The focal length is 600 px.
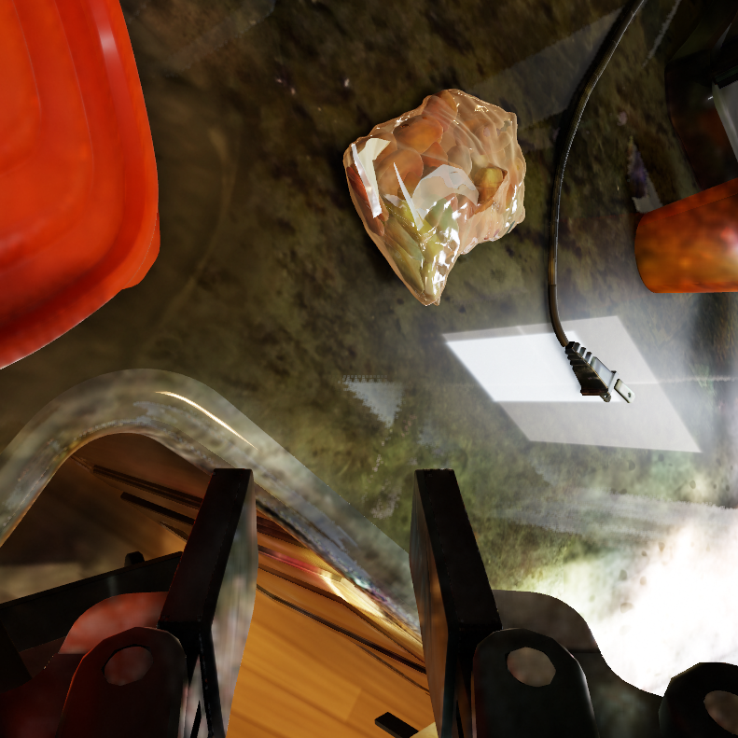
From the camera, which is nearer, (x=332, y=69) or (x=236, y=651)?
(x=236, y=651)

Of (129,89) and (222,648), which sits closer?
(222,648)

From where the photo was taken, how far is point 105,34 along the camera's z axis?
181 millimetres

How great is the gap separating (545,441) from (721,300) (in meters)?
0.273

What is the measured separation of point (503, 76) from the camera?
1.101ft

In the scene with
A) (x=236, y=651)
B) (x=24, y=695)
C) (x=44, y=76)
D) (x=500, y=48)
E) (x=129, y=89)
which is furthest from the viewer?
(x=500, y=48)

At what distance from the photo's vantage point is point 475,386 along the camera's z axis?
0.313m

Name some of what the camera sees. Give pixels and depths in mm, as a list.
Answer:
- orange cup (699,229): 385 mm
- clear packet (417,200): 241 mm
- power cable (592,381): 360 mm

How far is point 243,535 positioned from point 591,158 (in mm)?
374

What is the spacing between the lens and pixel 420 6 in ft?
0.970

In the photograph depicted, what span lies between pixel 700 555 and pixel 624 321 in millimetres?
209

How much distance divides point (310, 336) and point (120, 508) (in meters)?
0.966

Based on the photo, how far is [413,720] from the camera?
151.5 centimetres

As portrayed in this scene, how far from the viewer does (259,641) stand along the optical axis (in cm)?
124.2

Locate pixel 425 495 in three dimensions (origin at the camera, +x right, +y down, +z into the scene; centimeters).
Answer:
(0.9, 2.1, 9.7)

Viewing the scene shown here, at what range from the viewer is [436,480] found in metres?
0.101

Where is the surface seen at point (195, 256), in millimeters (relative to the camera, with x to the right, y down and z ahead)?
(-63, -41, 217)

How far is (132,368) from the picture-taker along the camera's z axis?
201 mm
